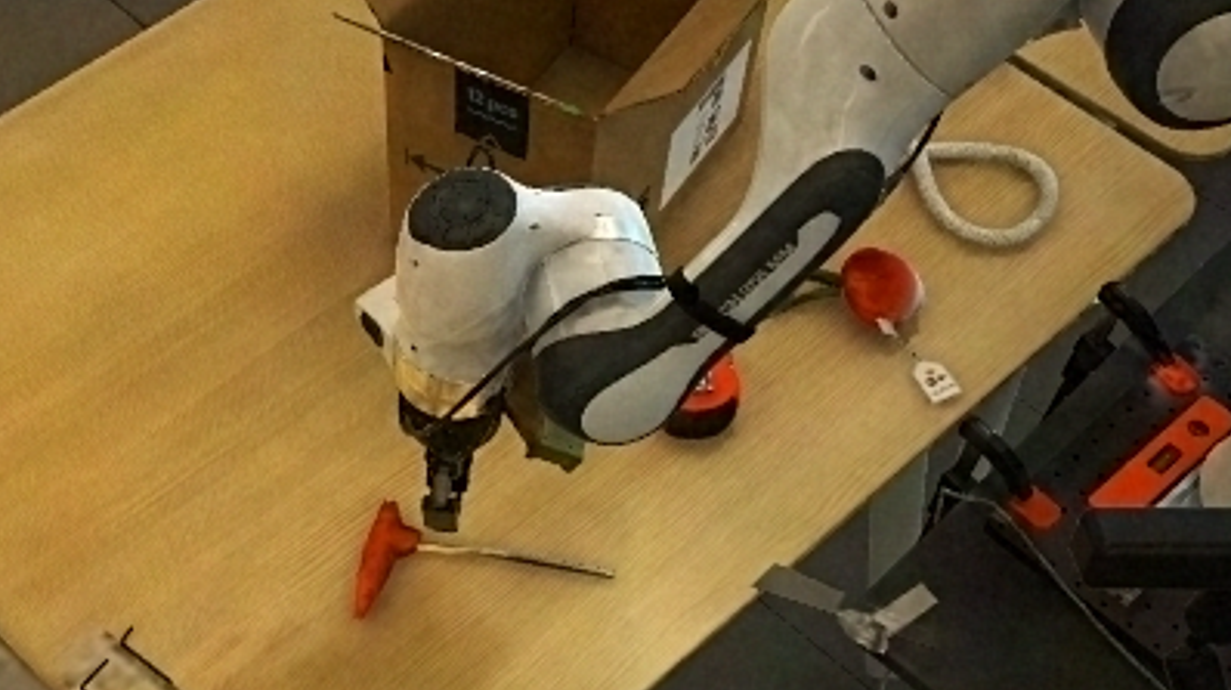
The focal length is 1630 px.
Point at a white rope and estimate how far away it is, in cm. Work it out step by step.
Location: (960, 230)
Endpoints: (921, 194), (1057, 194)
Apparent size = 1057 - 921 = 136 px
True size ~ 13.0 cm
Depth = focal length * true size / apparent size = 1630 * 13.0 / 136 = 155.8 cm
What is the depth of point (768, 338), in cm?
151.9
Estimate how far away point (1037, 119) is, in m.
1.657
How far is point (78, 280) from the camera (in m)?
1.570
